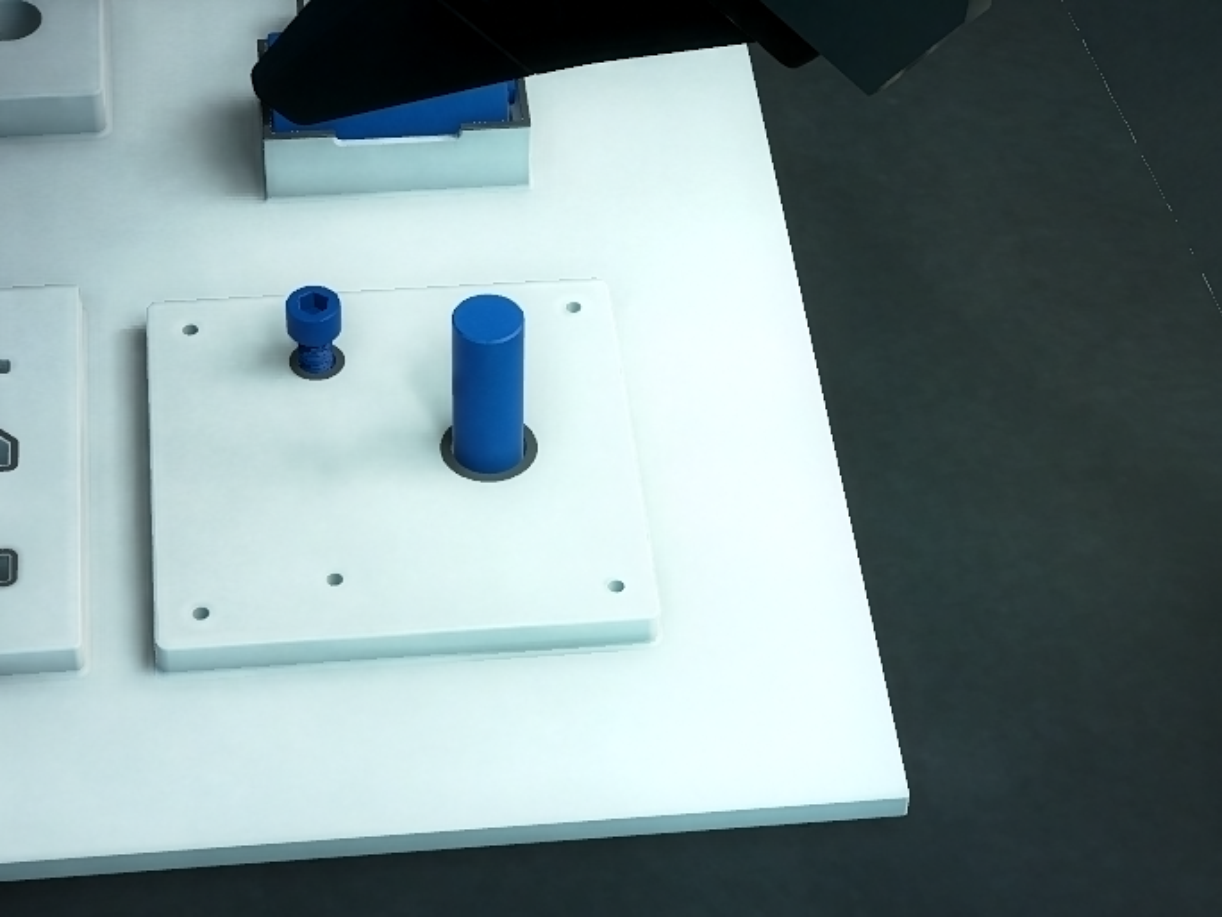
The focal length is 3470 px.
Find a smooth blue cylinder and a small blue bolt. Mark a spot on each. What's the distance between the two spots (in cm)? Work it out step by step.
Smooth blue cylinder: at (492, 324), depth ≈ 76.3 cm
Small blue bolt: at (315, 328), depth ≈ 79.5 cm
Gap in the image plane ≈ 4.2 cm
Depth gap = 79.5 - 76.3 = 3.2 cm
Distance = √(gap in the image plane² + depth gap²) = √(4.2² + 3.2²) = 5.3 cm
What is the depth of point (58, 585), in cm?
75.9
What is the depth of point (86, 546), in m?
0.779
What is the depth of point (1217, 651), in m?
0.780
